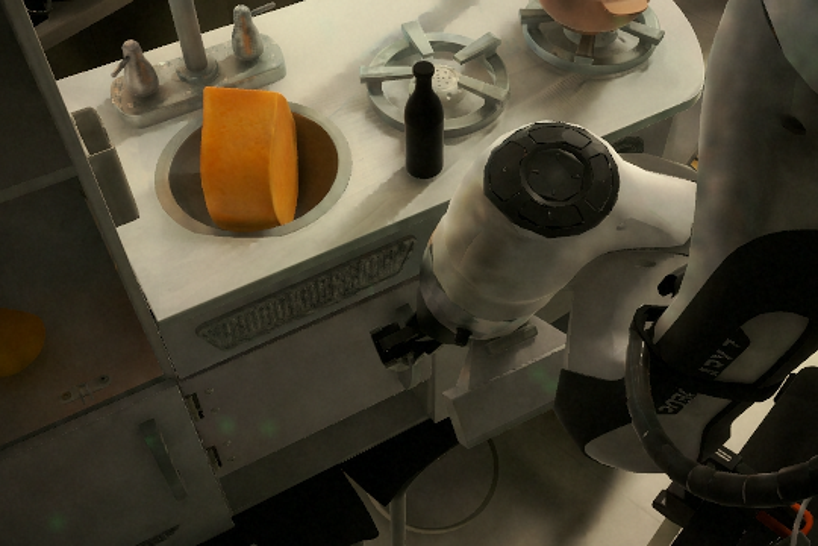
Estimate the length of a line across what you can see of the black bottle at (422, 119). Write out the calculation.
True size ≈ 3.1 cm
Endpoints: (404, 119), (443, 119)
Apparent size = 443 − 404 = 39 px
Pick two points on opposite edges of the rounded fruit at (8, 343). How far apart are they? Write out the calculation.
True size ≈ 5.3 cm
Endpoints: (8, 309), (8, 375)
Apparent size = 375 − 309 = 66 px
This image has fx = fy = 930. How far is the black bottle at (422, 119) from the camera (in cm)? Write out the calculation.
Depth = focal length × true size ÷ apparent size = 930 × 3.1 ÷ 39 = 73.9 cm
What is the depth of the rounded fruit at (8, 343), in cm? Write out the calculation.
Depth = focal length × true size ÷ apparent size = 930 × 5.3 ÷ 66 = 74.7 cm
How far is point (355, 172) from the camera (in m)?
0.78
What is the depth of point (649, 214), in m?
0.51
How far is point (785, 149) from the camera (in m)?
0.34
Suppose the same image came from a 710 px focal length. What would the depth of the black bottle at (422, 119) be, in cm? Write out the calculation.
Depth = focal length × true size ÷ apparent size = 710 × 3.1 ÷ 39 = 56.4 cm
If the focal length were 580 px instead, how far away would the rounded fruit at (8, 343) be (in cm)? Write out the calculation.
Depth = focal length × true size ÷ apparent size = 580 × 5.3 ÷ 66 = 46.6 cm
